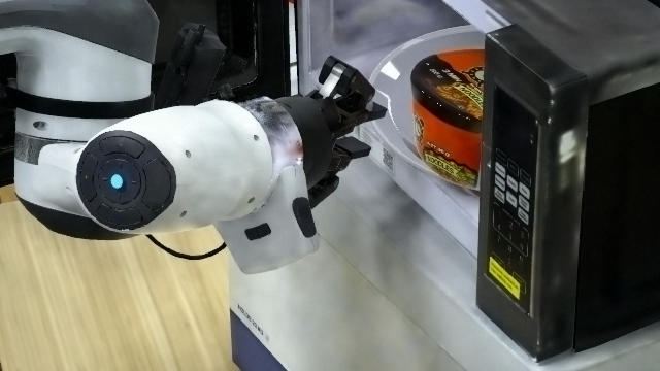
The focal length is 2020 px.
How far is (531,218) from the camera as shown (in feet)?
4.801

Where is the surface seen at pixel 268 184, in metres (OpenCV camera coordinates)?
(-0.045, 0.000, 1.470)

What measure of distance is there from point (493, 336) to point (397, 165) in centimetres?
20.9

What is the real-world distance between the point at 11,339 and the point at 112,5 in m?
0.720

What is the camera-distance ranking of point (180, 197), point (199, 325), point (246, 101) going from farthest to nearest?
1. point (199, 325)
2. point (246, 101)
3. point (180, 197)

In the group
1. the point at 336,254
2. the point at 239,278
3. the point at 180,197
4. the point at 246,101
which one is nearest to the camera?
the point at 180,197

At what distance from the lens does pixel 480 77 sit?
1.653m

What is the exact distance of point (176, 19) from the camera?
5.726 feet

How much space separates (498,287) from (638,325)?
117 mm

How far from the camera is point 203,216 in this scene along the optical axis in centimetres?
141.3

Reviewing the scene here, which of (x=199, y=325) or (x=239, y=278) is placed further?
(x=199, y=325)

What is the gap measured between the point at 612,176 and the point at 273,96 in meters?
0.440

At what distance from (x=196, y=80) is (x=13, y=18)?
0.182 m

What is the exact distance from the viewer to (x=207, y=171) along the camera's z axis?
1.394m

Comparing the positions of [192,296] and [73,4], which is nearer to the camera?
[73,4]

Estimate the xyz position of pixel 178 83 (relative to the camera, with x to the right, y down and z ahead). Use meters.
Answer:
(-0.115, -0.078, 1.543)

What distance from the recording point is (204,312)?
2.109 m

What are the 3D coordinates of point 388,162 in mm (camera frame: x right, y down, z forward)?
(49, -20, 1716)

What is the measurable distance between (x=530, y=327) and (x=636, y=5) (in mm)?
251

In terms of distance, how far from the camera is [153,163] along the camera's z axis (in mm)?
1368

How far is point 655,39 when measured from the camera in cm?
143.3

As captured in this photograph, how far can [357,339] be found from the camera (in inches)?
69.62

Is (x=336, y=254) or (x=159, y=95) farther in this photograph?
(x=336, y=254)
